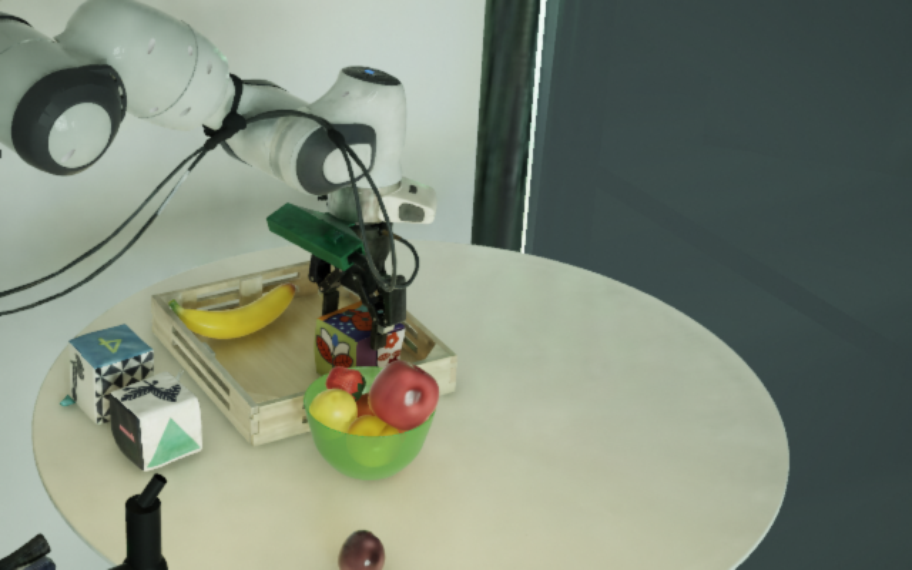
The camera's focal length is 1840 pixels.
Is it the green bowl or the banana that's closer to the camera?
The green bowl is nearer the lens.
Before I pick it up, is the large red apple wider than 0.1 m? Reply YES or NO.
NO
